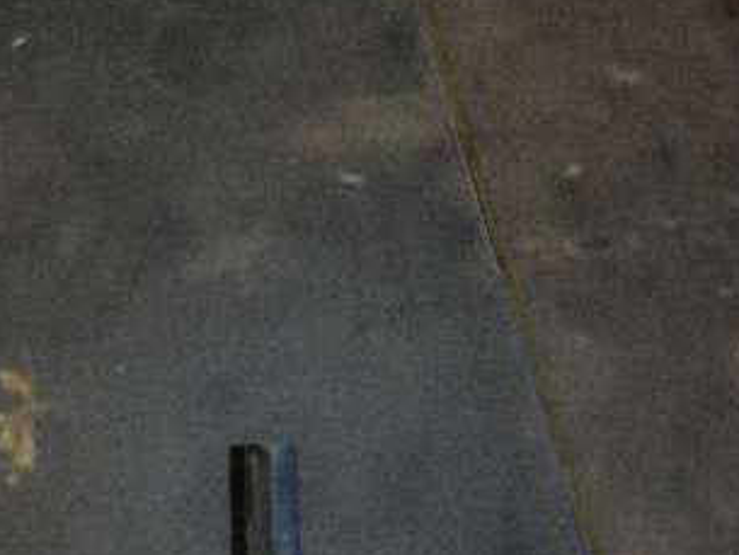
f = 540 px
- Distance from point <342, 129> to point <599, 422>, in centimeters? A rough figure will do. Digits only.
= 10
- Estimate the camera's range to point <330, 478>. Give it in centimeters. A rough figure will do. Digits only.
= 12
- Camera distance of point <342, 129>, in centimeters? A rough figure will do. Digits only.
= 15
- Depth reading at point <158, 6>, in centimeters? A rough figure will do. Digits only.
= 15
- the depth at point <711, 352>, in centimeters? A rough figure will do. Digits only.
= 17
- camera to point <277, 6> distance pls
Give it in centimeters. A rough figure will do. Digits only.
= 16
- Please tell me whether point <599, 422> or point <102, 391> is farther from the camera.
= point <599, 422>
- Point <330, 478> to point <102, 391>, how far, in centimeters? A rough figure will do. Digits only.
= 6
